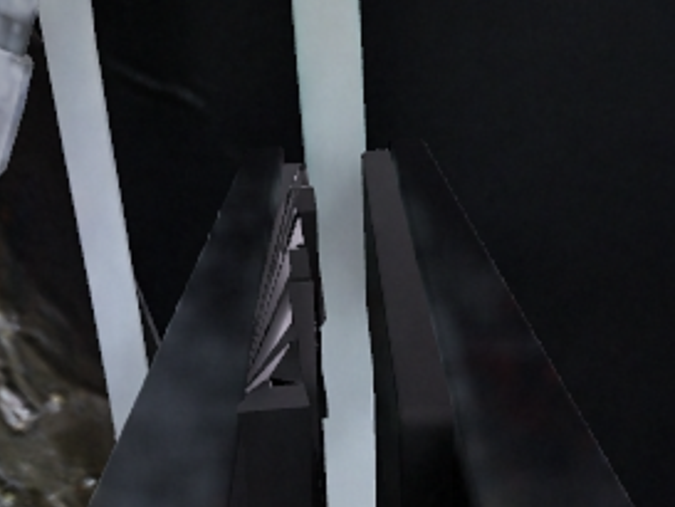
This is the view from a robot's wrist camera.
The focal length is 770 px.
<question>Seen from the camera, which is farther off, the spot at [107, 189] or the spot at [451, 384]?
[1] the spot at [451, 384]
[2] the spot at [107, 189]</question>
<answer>2</answer>
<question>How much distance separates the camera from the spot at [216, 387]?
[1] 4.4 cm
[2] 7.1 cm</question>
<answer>1</answer>
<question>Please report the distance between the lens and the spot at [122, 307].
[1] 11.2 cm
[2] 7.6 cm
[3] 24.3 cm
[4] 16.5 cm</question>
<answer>1</answer>
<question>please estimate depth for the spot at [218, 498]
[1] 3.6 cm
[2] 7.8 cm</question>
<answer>1</answer>
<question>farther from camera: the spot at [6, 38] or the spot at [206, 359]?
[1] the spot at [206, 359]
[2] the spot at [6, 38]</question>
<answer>2</answer>
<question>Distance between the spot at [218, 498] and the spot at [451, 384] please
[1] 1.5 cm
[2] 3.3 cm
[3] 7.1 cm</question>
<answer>1</answer>
